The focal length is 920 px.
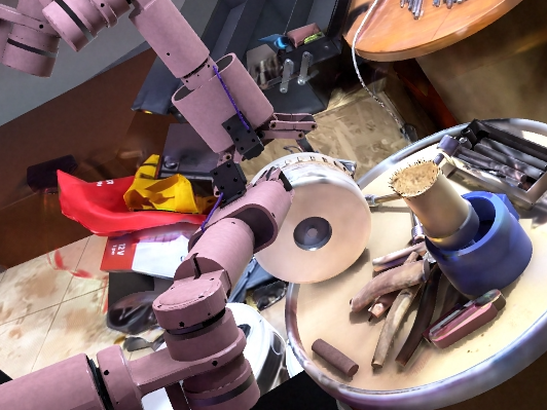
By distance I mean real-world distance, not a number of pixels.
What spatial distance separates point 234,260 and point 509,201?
1.152 feet

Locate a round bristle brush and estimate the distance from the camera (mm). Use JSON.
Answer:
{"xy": [422, 191], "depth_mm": 863}

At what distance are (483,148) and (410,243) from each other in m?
0.14

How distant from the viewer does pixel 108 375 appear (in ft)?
2.21

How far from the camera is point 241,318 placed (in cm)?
201.2

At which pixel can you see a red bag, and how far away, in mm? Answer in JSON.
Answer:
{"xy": [109, 211], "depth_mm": 2235}

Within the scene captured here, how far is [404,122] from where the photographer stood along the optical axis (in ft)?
5.62

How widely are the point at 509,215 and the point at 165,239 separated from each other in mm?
1370

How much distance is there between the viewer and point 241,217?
2.711 feet

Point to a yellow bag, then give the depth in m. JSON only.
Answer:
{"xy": [138, 193], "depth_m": 2.267}

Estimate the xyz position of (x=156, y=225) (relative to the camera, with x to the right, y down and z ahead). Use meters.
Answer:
(-0.272, 0.048, 2.139)

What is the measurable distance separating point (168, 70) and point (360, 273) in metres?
0.99

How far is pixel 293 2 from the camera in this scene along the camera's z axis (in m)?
2.07

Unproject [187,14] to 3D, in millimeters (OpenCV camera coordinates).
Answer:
(-195, -431, 2078)

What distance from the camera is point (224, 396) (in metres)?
0.70

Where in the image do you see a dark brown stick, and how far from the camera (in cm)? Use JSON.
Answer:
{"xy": [407, 348], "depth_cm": 92.7}

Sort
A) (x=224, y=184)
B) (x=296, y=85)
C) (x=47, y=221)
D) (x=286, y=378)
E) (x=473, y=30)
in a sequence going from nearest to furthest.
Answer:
(x=224, y=184)
(x=473, y=30)
(x=296, y=85)
(x=286, y=378)
(x=47, y=221)

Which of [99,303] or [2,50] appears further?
[99,303]

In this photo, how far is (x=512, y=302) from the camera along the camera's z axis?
0.90m

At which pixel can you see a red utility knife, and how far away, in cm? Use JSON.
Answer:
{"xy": [467, 324], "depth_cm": 89.8}

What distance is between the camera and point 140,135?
111.02 inches
